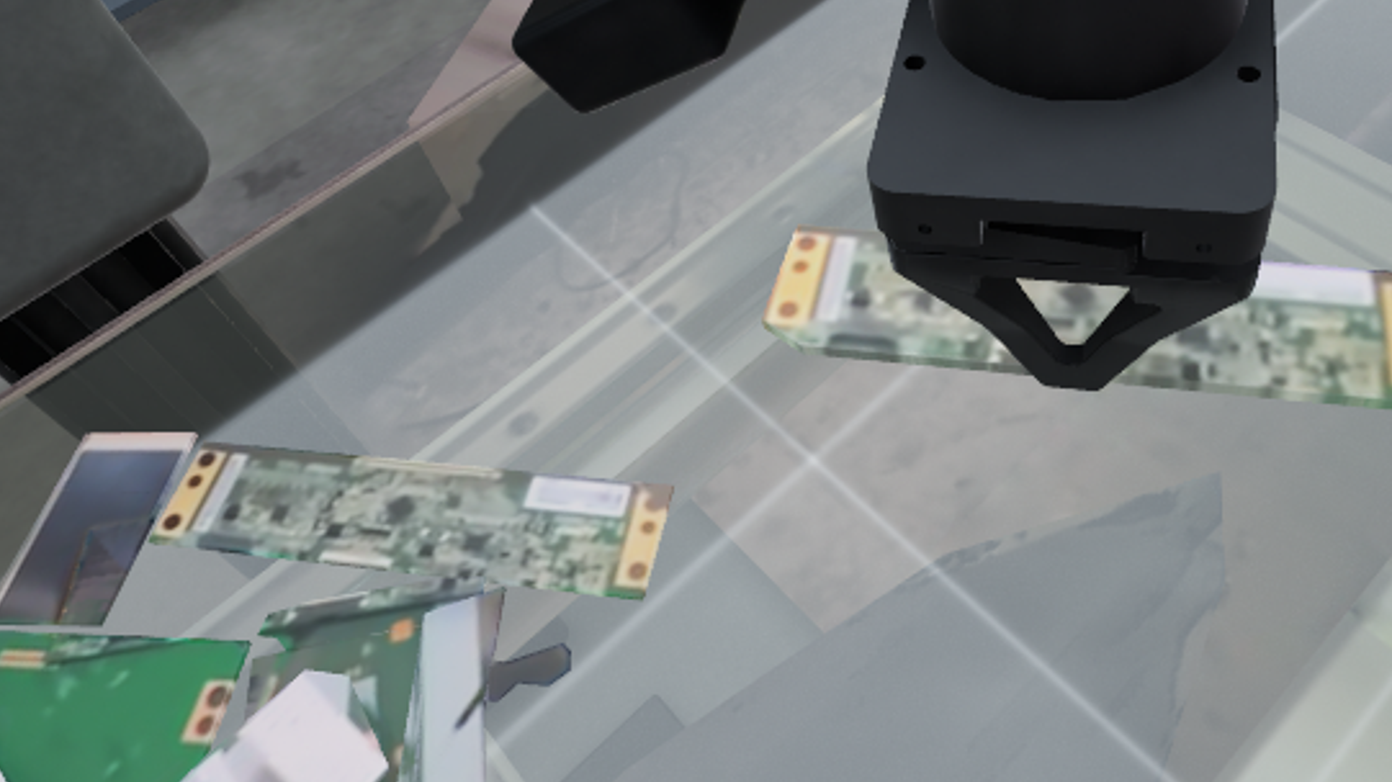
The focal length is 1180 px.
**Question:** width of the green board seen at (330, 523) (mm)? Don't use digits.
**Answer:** Thirty-five millimetres.

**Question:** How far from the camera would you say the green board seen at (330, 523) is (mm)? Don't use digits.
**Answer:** Three hundred forty-nine millimetres.

